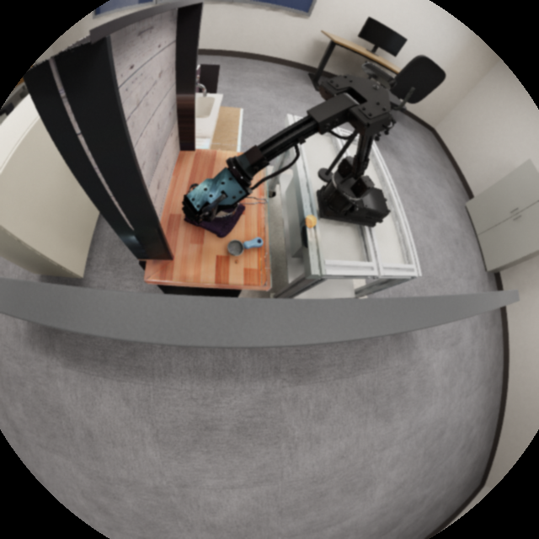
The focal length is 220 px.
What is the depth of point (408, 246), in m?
0.638
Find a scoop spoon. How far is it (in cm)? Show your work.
Pixel: (237, 248)
Opposite edges: (227, 248), (262, 244)
Size in the image = sqrt((262 - 227)**2 + (248 - 244)**2) = 35 px
Real size ~ 7.8 cm
Distance = focal length * real size / size in the image = 220 * 7.8 / 35 = 49.0 cm
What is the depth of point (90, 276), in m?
0.843
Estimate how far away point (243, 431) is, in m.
0.814
